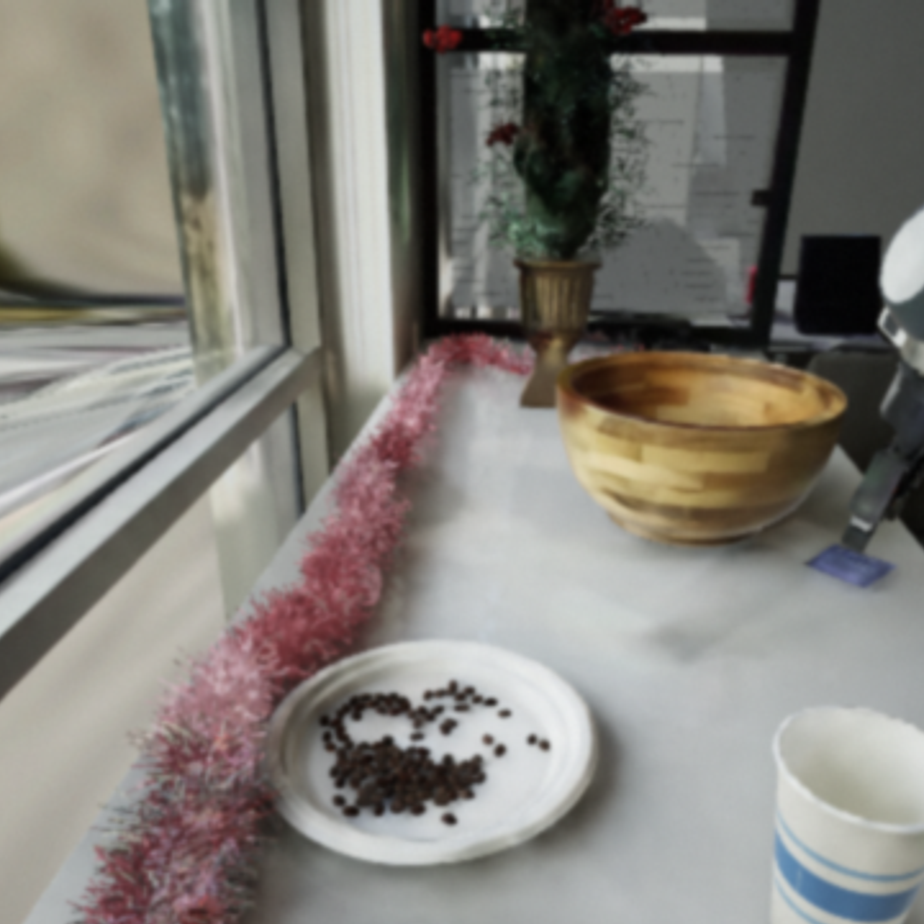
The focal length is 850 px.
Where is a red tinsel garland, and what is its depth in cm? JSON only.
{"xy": [193, 899], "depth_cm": 41.9}
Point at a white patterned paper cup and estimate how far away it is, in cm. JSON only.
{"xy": [845, 776], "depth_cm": 46.5}
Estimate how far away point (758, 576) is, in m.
0.827
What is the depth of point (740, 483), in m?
0.789
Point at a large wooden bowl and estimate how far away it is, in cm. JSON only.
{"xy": [727, 463], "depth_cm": 77.6}
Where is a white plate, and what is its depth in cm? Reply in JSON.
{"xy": [542, 699], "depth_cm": 61.9}
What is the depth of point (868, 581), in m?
0.809
